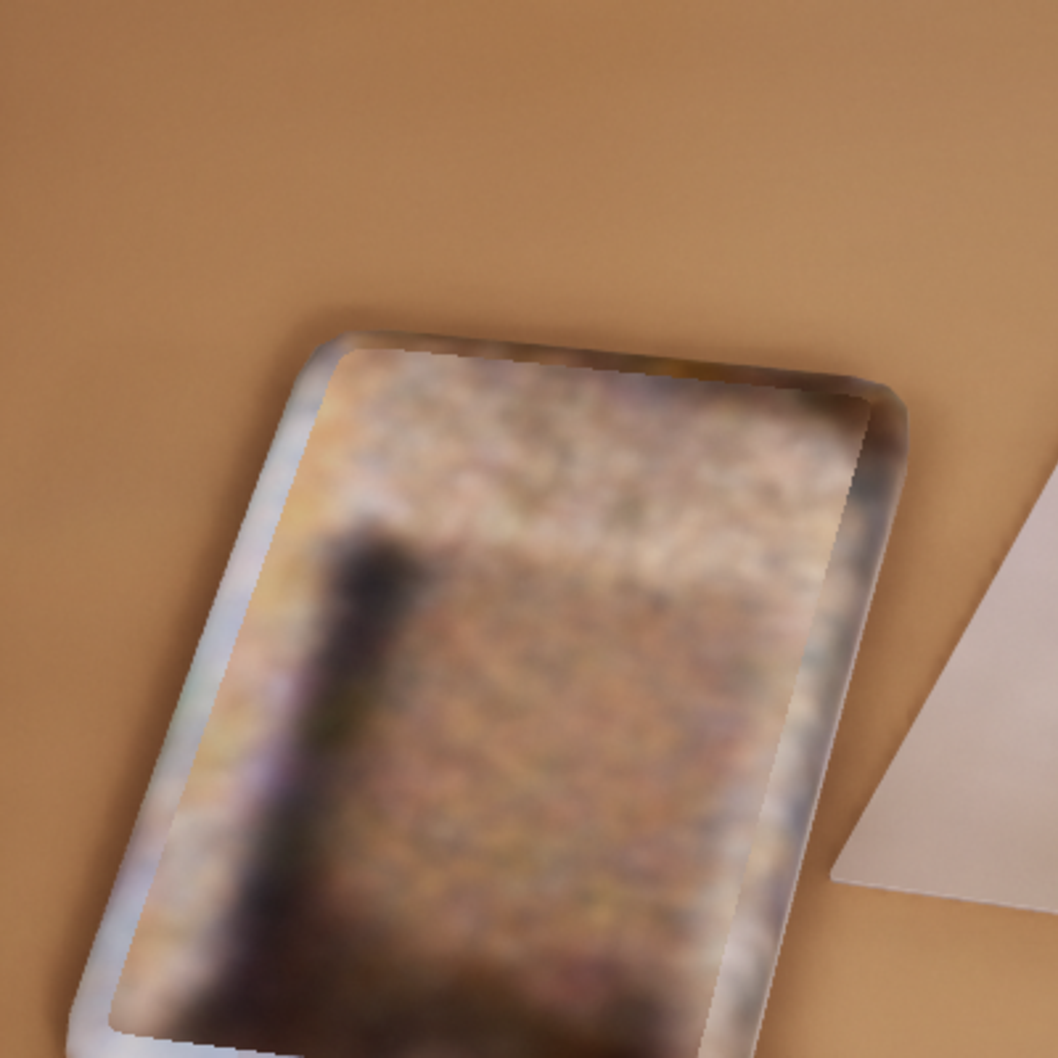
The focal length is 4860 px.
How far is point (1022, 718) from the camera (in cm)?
43.8
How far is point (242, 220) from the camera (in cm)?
47.1
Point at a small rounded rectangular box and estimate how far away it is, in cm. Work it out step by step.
Pixel: (506, 728)
Edges: (198, 647), (814, 809)
Span in the image = sqrt((814 - 198)^2 + (809 - 647)^2) = 637 px
Real span ≈ 5.6 cm
Distance = focal length * real span / span in the image = 4860 * 5.6 / 637 = 42.7 cm
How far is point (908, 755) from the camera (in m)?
0.435
